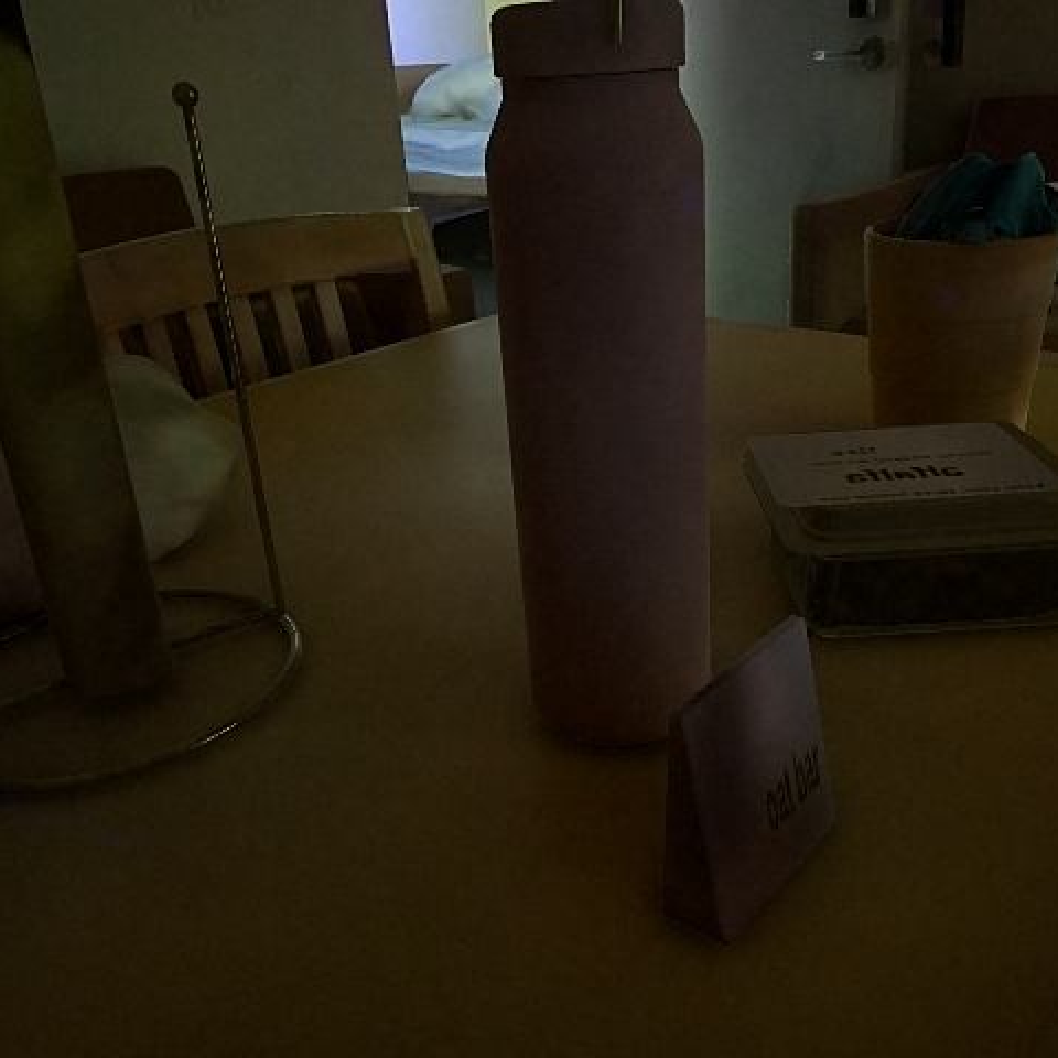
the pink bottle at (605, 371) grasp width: 7 cm.
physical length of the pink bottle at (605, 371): 22 cm.
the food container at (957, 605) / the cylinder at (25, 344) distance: 37 cm.
